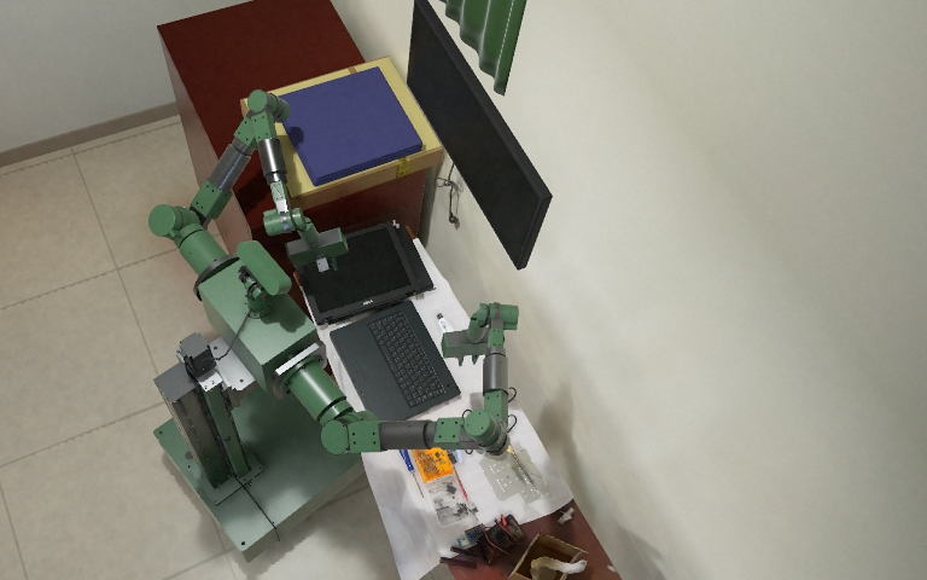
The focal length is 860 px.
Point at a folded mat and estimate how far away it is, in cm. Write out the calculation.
Location: (349, 133)
Edges: (292, 142), (401, 106)
Size in pixels = sqrt((401 - 292)**2 + (142 - 106)**2) = 115 px
Physical size ~ 35.1 cm
Distance from the camera = focal length * physical size / size in pixels = 860 * 35.1 / 115 = 262.5 cm
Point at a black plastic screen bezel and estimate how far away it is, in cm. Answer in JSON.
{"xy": [334, 314], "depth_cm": 253.9}
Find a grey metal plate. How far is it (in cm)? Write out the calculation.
Location: (491, 475)
Edges: (492, 488), (535, 466)
Size in pixels = sqrt((535 - 492)**2 + (488 - 466)**2) = 48 px
Physical size ~ 14.1 cm
Distance from the camera = focal length * physical size / size in pixels = 860 * 14.1 / 48 = 252.6 cm
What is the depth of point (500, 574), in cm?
229.2
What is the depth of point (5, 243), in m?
3.38
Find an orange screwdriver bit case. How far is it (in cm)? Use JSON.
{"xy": [430, 474], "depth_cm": 238.7}
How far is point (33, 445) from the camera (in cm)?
303.3
